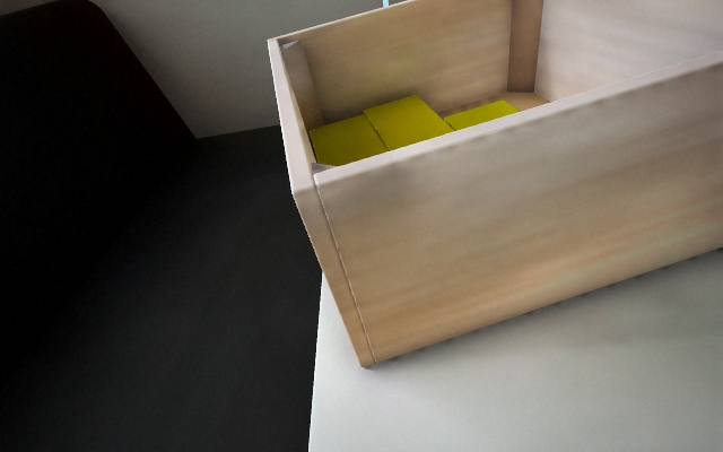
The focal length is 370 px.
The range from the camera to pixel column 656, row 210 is 9.2 centimetres.
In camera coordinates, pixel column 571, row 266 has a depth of 9.8 centimetres.
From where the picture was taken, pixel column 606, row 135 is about 7.4 centimetres away.
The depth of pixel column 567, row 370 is 9.4 centimetres.
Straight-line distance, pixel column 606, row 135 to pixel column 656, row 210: 3.5 centimetres.
